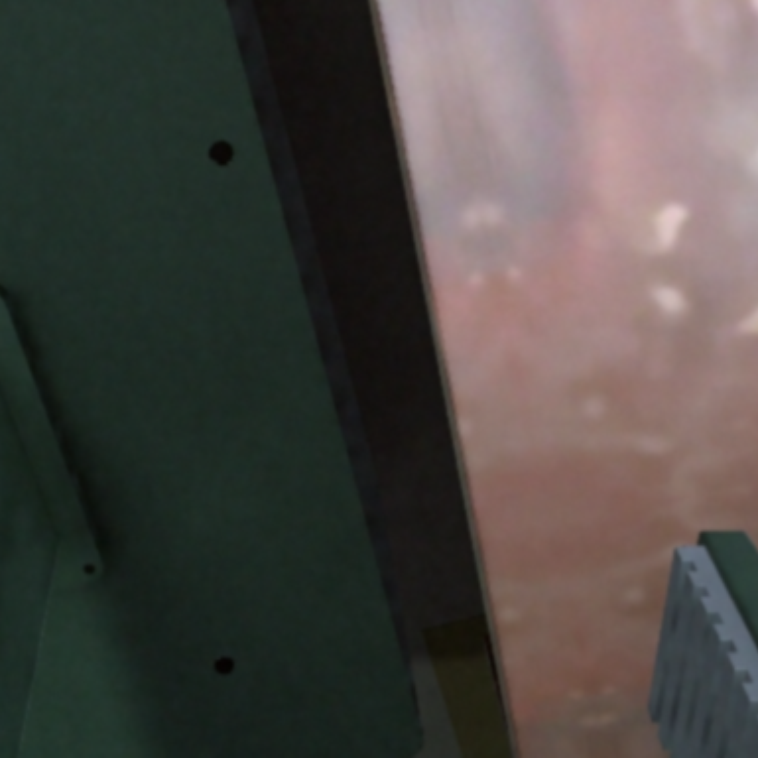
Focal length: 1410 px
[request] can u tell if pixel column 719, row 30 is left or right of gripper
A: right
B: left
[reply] A
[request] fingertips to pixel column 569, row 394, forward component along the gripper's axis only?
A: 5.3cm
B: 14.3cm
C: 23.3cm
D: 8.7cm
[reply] D
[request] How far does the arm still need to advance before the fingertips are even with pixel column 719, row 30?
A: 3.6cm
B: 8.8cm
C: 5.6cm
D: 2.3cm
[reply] B
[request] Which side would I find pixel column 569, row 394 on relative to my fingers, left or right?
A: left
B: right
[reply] B
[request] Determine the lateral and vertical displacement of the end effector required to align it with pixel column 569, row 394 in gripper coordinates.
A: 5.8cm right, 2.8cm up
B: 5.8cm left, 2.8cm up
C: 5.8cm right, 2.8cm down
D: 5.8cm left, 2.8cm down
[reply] C
